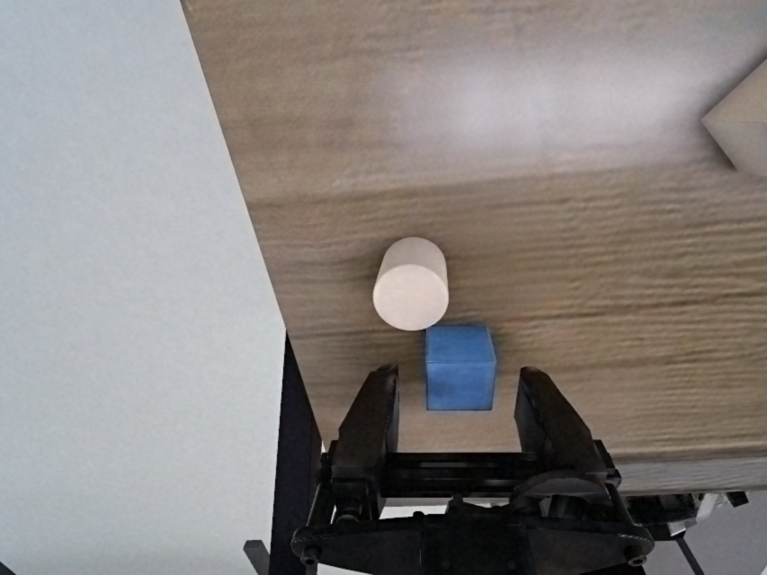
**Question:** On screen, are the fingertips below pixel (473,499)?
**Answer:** no

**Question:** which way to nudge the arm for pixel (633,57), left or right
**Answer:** right

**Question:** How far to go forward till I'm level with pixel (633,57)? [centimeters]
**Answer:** 2.5

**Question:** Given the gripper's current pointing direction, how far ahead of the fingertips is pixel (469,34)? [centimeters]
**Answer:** 2.5

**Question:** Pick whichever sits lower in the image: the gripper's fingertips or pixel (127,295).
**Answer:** the gripper's fingertips

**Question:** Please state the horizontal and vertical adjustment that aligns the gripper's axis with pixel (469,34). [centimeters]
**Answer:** right by 0.1, then up by 13.3

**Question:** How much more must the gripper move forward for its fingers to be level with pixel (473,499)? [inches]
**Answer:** 1.1

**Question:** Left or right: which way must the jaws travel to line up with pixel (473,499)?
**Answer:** right

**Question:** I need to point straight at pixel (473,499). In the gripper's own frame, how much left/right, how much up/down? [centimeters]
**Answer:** right by 1.7, then down by 12.7

